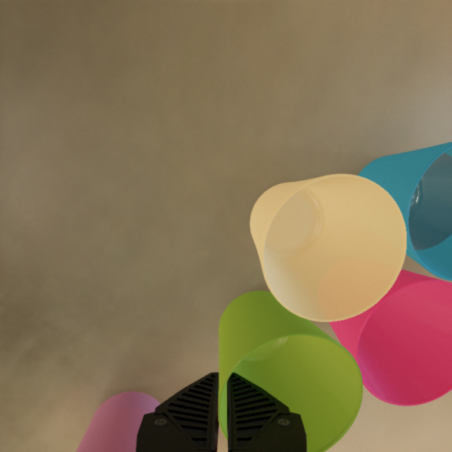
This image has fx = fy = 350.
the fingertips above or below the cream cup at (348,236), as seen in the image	below
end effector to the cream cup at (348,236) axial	44 millimeters
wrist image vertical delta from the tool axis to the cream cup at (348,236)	85 millimeters up
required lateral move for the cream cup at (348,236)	right
